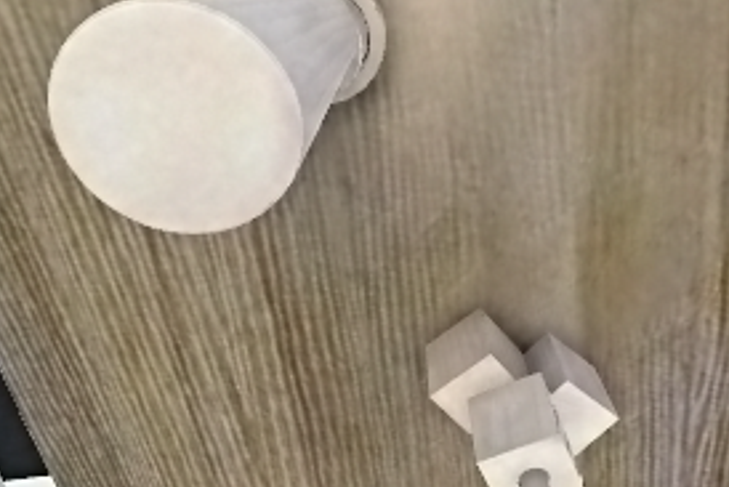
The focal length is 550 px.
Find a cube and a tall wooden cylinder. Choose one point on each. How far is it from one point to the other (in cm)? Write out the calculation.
Cube: at (538, 440), depth ≈ 17.3 cm
Tall wooden cylinder: at (182, 139), depth ≈ 6.7 cm
Offset in the image plane ≈ 10.6 cm
Depth offset = 17.3 - 6.7 = 10.6 cm
Distance = √(offset in the image plane² + depth offset²) = √(10.6² + 10.6²) = 15.0 cm
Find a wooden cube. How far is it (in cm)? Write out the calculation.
Pixel: (474, 352)
Opposite edges: (436, 404), (505, 335)
Apparent span = √((505 - 436)² + (404 - 335)²) = 98 px
Real span ≈ 3.8 cm
Depth = focal length · real span / apparent span = 550 · 3.8 / 98 = 21.3 cm
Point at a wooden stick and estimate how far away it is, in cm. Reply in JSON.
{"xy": [538, 485], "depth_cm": 17.2}
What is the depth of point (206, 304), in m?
0.212
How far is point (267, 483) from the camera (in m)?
0.247
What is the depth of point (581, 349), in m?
0.234
